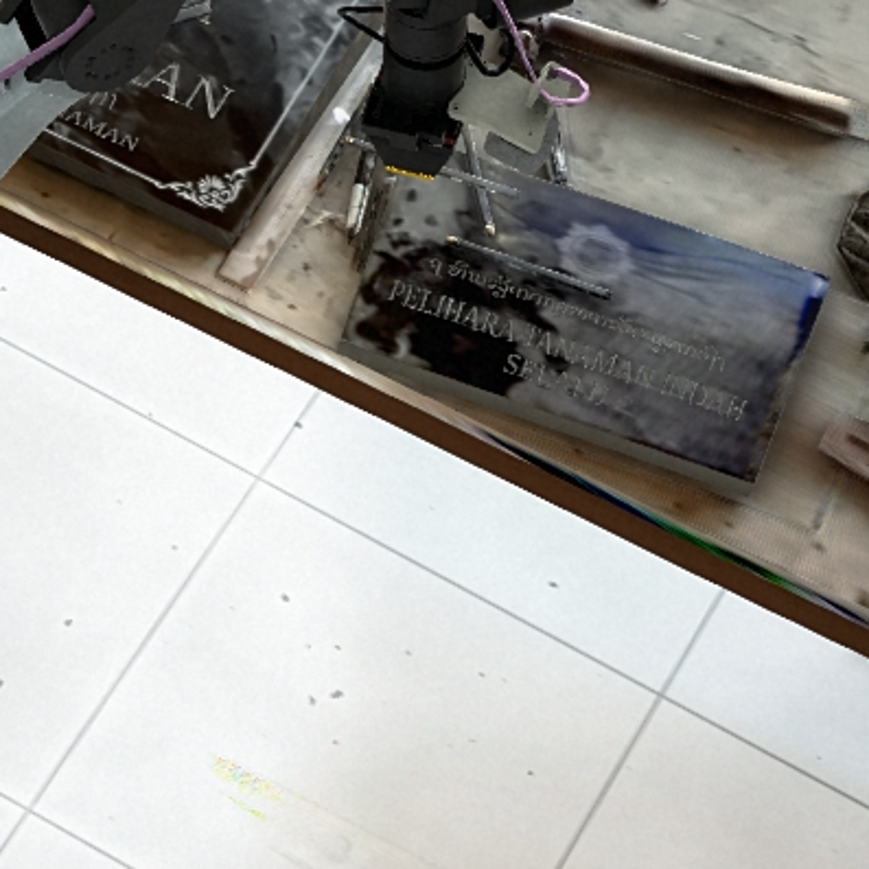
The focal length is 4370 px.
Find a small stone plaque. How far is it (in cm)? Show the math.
Position in the image: (684, 314)
Edge pixels: (374, 242), (790, 387)
Span in the image = sqrt((790 - 374)^2 + (387 - 242)^2) = 441 px
True span: about 31.7 cm
Distance = focal length * true span / span in the image = 4370 * 31.7 / 441 = 314.1 cm
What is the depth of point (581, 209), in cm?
323.7
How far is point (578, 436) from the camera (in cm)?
312.8
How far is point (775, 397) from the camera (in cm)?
314.7
